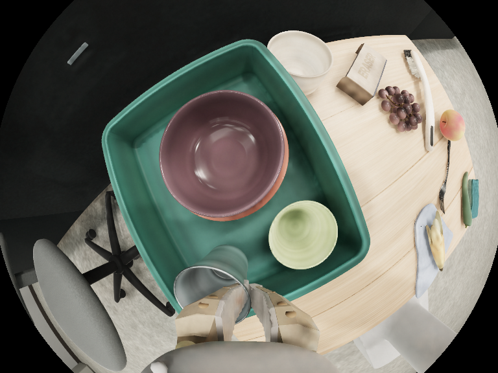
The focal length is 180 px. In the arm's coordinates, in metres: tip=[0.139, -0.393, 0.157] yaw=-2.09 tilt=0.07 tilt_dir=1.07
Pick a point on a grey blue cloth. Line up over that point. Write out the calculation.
Grey blue cloth: pixel (425, 256)
Spot straight below the gripper: (252, 260)
Error right in the image ≈ 0.374 m
Error up in the image ≈ -0.038 m (as if seen from straight overhead; perspective puts the point's pixel above the landing spot)
Image right, in the arm's axes = (cos(yaw), sin(yaw)) = (cos(-2.09), sin(-2.09)) = (-0.496, -0.868)
Image up, in the arm's axes = (-sin(yaw), cos(yaw)) = (0.868, -0.496)
Move = error right × image right + error up × image up = 0.374 × (-0.496, -0.868) + (-0.038) × (0.868, -0.496) = (-0.218, -0.306) m
New position = tip + move = (0.139, -0.393) + (-0.218, -0.306) = (-0.079, -0.699) m
Length of the move = √((-0.218)² + (-0.306)²) = 0.376 m
Lined up before the move (within 0.02 m)? 0.376 ≥ 0.02, so no
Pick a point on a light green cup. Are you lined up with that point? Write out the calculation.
Light green cup: pixel (308, 236)
Spot straight below the gripper: (252, 260)
Error right in the image ≈ 0.082 m
Error up in the image ≈ 0.039 m
Image right, in the arm's axes = (cos(yaw), sin(yaw)) = (cos(-2.09), sin(-2.09)) = (-0.496, -0.868)
Image up, in the arm's axes = (-sin(yaw), cos(yaw)) = (0.868, -0.496)
Move = error right × image right + error up × image up = 0.082 × (-0.496, -0.868) + 0.039 × (0.868, -0.496) = (-0.007, -0.091) m
New position = tip + move = (0.139, -0.393) + (-0.007, -0.091) = (0.132, -0.484) m
Length of the move = √((-0.007)² + (-0.091)²) = 0.091 m
Lined up (within 0.02 m)? 0.091 ≥ 0.02, so no
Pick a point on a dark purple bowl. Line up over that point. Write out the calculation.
Dark purple bowl: pixel (242, 136)
Spot straight below the gripper: (252, 260)
Error right in the image ≈ -0.012 m
Error up in the image ≈ 0.181 m
Image right, in the arm's axes = (cos(yaw), sin(yaw)) = (cos(-2.09), sin(-2.09)) = (-0.496, -0.868)
Image up, in the arm's axes = (-sin(yaw), cos(yaw)) = (0.868, -0.496)
Move = error right × image right + error up × image up = -0.012 × (-0.496, -0.868) + 0.181 × (0.868, -0.496) = (0.163, -0.079) m
New position = tip + move = (0.139, -0.393) + (0.163, -0.079) = (0.302, -0.472) m
Length of the move = √(0.163² + (-0.079)²) = 0.181 m
Lined up before the move (within 0.02 m)? 0.181 ≥ 0.02, so no
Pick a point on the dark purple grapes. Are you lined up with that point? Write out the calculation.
Dark purple grapes: pixel (407, 108)
Spot straight below the gripper: (252, 260)
Error right in the image ≈ 0.285 m
Error up in the image ≈ 0.253 m
Image right, in the arm's axes = (cos(yaw), sin(yaw)) = (cos(-2.09), sin(-2.09)) = (-0.496, -0.868)
Image up, in the arm's axes = (-sin(yaw), cos(yaw)) = (0.868, -0.496)
Move = error right × image right + error up × image up = 0.285 × (-0.496, -0.868) + 0.253 × (0.868, -0.496) = (0.078, -0.373) m
New position = tip + move = (0.139, -0.393) + (0.078, -0.373) = (0.217, -0.766) m
Length of the move = √(0.078² + (-0.373)²) = 0.381 m
Lined up (within 0.02 m)? 0.381 ≥ 0.02, so no
